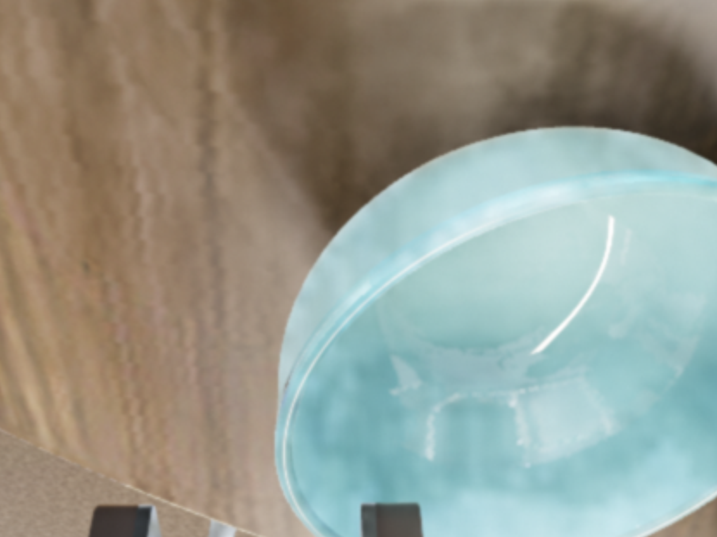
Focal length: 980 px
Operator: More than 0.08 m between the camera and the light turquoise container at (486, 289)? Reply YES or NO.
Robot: YES
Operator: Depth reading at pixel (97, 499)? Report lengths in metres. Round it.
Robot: ~1.91 m
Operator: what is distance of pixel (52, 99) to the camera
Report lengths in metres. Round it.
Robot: ~0.15 m
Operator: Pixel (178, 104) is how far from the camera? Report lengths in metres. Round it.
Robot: ~0.15 m
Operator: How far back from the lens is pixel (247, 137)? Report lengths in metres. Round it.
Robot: ~0.16 m
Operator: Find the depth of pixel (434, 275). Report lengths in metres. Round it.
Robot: ~0.16 m
